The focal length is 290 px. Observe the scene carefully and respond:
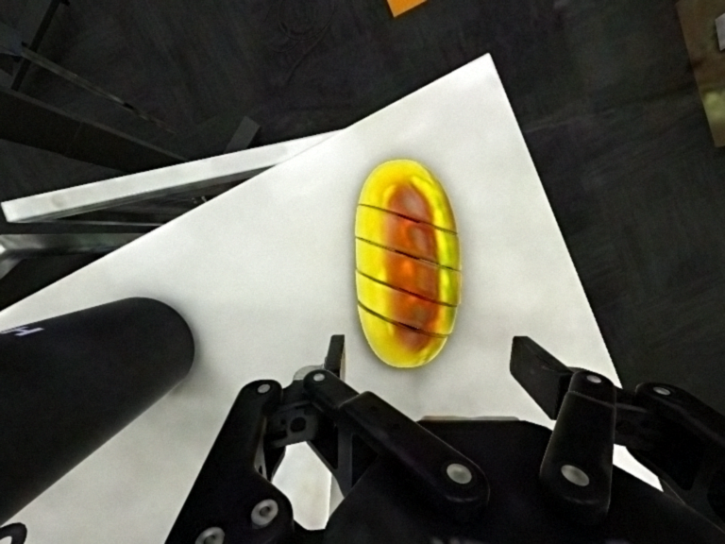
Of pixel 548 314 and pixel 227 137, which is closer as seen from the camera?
pixel 548 314

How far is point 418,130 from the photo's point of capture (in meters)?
0.217

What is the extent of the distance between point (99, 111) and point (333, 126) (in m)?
0.960

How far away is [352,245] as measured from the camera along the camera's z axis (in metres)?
0.229

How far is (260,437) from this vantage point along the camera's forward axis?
0.268 feet

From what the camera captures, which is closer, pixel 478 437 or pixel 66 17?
pixel 478 437

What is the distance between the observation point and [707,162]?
4.046 feet

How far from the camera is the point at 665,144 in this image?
122.2cm

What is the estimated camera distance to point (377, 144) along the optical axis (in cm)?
21.8

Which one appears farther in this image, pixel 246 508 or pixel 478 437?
pixel 478 437

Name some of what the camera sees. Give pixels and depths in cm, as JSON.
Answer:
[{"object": "yellow bread", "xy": [410, 202], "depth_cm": 19.4}]

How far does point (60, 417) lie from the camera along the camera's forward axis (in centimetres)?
13.3

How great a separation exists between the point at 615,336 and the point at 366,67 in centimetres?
161.3

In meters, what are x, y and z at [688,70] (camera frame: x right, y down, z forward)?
(1.320, -0.816, 1.182)

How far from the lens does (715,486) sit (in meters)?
0.080

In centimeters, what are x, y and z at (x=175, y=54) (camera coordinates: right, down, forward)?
(-74.9, -87.0, 116.7)

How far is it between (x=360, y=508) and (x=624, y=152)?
1694 millimetres

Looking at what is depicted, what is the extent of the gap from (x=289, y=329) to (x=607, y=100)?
161.6 cm
